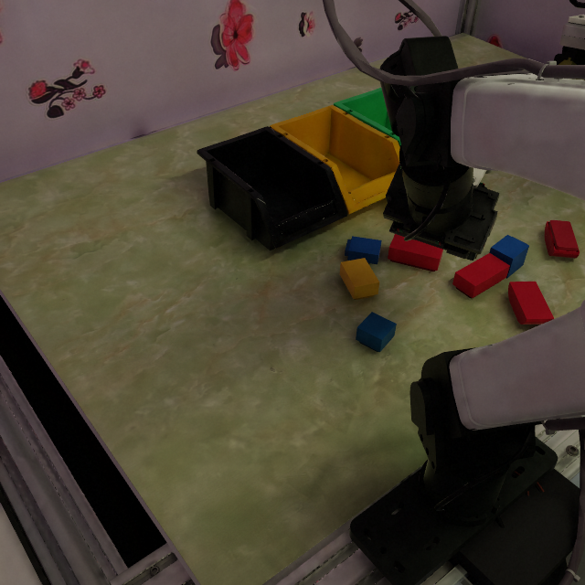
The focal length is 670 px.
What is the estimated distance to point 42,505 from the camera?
637mm

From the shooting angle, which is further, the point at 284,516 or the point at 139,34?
the point at 139,34

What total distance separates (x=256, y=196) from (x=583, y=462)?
0.462m

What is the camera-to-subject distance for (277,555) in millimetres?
555

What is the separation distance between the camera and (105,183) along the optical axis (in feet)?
3.191

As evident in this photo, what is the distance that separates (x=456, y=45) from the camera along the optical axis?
1396 mm

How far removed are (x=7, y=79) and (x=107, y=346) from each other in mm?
453

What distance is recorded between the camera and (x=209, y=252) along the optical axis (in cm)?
85.6

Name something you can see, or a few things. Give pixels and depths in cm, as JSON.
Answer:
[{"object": "yellow-orange container", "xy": [345, 143], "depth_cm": 100.3}, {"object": "small blue toy brick", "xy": [375, 333], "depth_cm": 71.9}, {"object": "black container", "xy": [284, 209], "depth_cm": 92.6}]

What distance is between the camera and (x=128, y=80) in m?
1.045

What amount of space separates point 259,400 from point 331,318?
0.477ft

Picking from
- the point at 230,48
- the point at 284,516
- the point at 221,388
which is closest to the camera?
the point at 284,516

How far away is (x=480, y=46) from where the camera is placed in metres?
1.395

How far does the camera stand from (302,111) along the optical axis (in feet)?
3.788

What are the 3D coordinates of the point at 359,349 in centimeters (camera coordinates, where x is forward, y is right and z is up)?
(73.4, 7.4, -6.3)

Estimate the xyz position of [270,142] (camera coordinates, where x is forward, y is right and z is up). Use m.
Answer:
(0.943, -0.032, 0.213)

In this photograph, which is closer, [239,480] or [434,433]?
[434,433]

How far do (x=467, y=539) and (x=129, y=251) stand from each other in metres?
0.533
